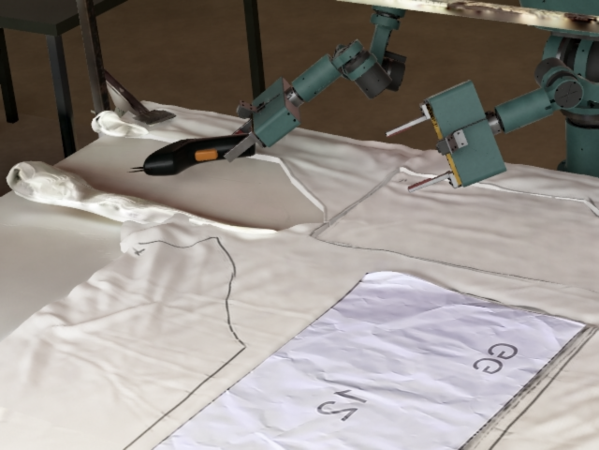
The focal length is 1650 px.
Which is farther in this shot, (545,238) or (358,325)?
(545,238)

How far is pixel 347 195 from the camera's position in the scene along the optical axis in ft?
9.42

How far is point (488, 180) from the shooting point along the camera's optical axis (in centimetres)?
286.5

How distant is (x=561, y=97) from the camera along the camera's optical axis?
8.563 feet

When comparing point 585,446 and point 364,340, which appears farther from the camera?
point 364,340

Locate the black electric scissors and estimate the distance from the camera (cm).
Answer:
(203, 152), 296.3 cm

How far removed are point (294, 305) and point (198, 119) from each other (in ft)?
2.59

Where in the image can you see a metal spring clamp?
(123, 104)

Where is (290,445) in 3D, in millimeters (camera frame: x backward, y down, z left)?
(-2164, 289, 12)

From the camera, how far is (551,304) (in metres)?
2.45

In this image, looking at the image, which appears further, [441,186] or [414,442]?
[441,186]

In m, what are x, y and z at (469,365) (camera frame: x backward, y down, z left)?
(-2.308, 0.196, -0.238)

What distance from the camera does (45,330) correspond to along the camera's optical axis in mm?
2503

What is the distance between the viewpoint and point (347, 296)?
2515 millimetres

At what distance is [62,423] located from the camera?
7.459 feet

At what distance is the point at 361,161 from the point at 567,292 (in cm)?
62.1

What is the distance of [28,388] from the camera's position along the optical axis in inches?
93.10

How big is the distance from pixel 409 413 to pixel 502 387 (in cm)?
13.8

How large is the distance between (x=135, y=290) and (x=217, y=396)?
0.36m
